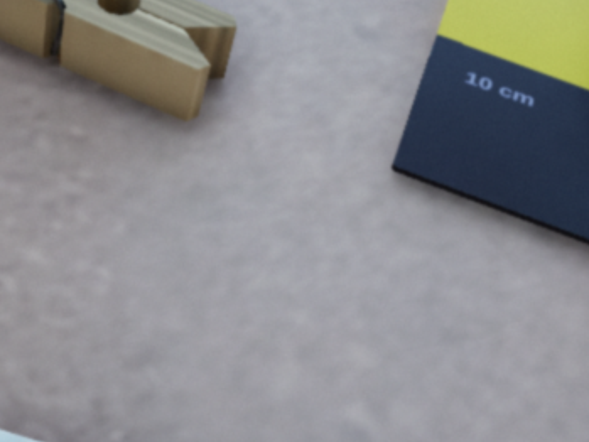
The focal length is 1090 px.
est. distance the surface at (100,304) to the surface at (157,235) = 13 millimetres
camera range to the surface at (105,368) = 116 millimetres
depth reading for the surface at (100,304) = 121 millimetres
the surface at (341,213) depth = 139 millimetres
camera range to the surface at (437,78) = 157 millimetres
